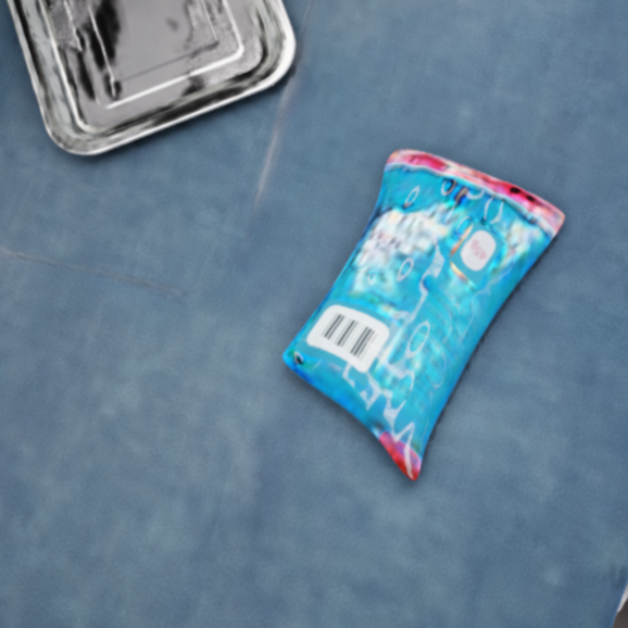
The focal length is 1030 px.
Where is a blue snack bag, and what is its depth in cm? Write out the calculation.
Position in the image: (416, 305)
Edge pixels: (348, 412), (485, 174)
Span in pixels = sqrt((485 - 348)^2 + (412 - 174)^2) = 275 px
Physical span: about 17.9 cm
Depth = focal length * physical span / span in pixels = 1030 * 17.9 / 275 = 67.0 cm
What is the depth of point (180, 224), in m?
0.716
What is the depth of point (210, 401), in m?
0.684
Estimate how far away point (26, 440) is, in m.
0.694
